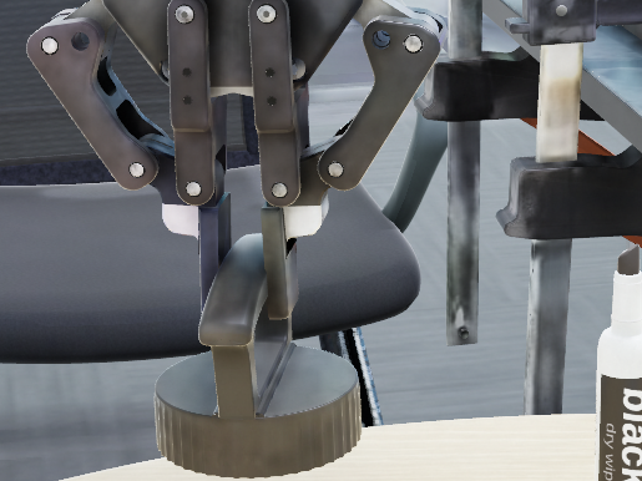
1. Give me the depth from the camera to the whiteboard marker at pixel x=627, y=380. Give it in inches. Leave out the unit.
23.4
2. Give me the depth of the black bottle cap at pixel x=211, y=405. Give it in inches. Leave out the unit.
26.2
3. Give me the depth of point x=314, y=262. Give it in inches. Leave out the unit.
69.9
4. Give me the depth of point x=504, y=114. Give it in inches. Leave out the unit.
45.6
